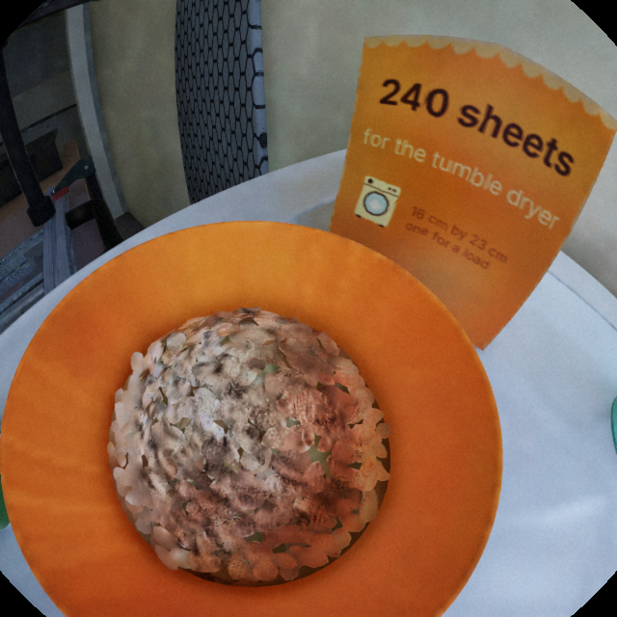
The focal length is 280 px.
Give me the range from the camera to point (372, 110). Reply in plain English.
In this image, the depth of point (372, 110) is roughly 0.094 m.

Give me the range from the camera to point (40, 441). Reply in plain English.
In this image, the depth of point (40, 441) is roughly 0.043 m.

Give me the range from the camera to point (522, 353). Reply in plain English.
In this image, the depth of point (522, 353) is roughly 0.133 m.

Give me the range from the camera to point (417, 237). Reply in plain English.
In this image, the depth of point (417, 237) is roughly 0.120 m.

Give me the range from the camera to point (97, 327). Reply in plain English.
In this image, the depth of point (97, 327) is roughly 0.072 m.

